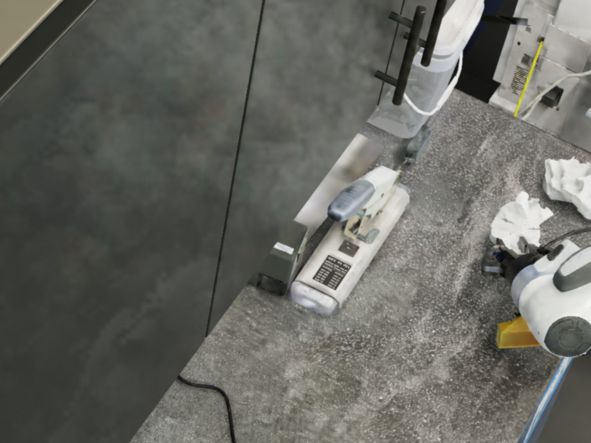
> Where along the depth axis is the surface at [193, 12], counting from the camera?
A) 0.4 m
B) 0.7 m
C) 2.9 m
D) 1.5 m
D
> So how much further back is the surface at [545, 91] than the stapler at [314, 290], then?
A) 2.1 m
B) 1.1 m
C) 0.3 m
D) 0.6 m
D
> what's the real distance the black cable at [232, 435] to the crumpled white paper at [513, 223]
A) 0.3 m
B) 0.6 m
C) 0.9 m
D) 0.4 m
B
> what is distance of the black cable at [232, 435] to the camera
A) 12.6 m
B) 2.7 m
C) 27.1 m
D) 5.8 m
B
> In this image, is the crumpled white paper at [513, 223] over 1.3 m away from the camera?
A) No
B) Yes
B
